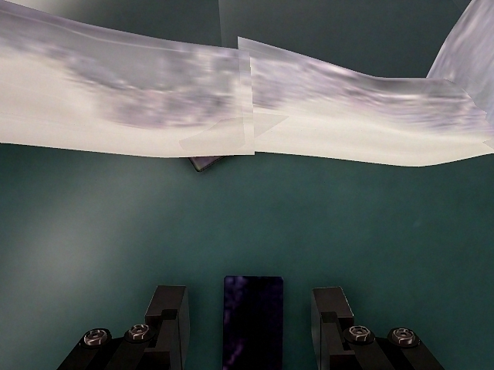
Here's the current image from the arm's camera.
How far must the end effector travel sideways and vertically to aim directly at the spot at (x=394, y=252)? I need it in m.
0.043 m to the right; 0.013 m up

How far must the end effector travel sideways and vertically to aim directly at the spot at (x=29, y=261)? I need it in m.
0.067 m to the left; 0.010 m up

How far must the end effector travel sideways and vertically to aim directly at the spot at (x=208, y=187)? I need it in m.
0.013 m to the left; 0.032 m up

Would moving the gripper 0.03 m in its pointing direction leave it still before the spot at (x=29, y=261)? True or false?
False

Robot, how far forward along the approach axis is the spot at (x=394, y=252) from your fingertips? I need it in m.
0.011 m

The spot at (x=208, y=187) — how far ahead of the fingertips along the approach axis? I need it in m.
0.018 m

